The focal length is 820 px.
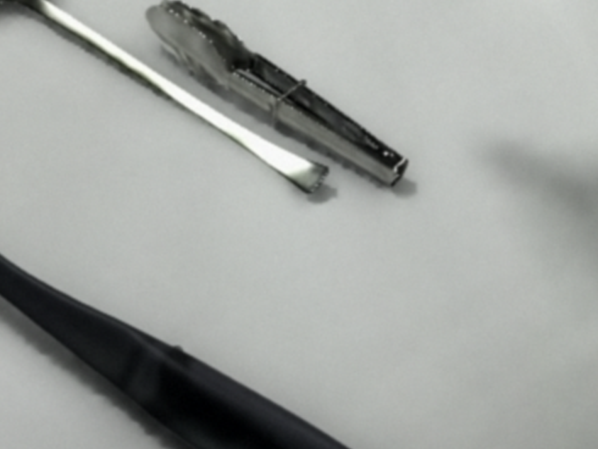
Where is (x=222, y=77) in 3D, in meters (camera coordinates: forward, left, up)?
(0.509, 0.048, 0.092)

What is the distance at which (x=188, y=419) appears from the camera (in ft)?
1.126

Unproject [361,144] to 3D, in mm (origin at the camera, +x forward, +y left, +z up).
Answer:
(483, -36, 47)

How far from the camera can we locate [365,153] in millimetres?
480

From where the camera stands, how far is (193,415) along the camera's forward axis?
13.48 inches

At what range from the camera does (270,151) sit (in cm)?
48.8

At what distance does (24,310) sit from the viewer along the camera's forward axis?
1.203 feet

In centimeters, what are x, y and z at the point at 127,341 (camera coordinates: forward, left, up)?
(35.2, 7.3, -5.0)

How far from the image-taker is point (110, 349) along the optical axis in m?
0.356

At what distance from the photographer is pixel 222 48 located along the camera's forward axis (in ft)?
1.759

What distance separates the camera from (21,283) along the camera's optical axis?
0.366m

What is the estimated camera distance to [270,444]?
1.107 feet
